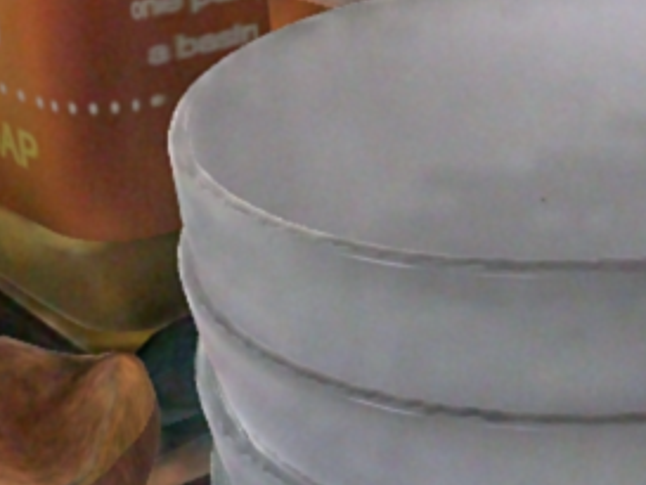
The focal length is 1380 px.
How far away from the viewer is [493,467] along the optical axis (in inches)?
7.24

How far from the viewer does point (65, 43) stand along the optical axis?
380 millimetres

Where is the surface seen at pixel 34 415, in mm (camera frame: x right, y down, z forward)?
(-72, 43, 349)

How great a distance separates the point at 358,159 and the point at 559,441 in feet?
0.383

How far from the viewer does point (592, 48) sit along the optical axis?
28.8 cm

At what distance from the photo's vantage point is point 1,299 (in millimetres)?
461

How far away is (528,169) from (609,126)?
0.063 ft

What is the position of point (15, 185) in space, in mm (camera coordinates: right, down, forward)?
(-94, -17, 422)

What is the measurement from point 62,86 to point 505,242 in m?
0.152

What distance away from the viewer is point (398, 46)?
284 mm

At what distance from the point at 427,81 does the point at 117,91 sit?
0.125m

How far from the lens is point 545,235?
0.293 meters

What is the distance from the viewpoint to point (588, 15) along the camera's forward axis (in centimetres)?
28.5

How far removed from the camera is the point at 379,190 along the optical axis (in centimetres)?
28.8

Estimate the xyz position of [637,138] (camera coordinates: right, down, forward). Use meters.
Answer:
(0.066, -0.022, 0.290)

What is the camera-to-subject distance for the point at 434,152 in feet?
0.961
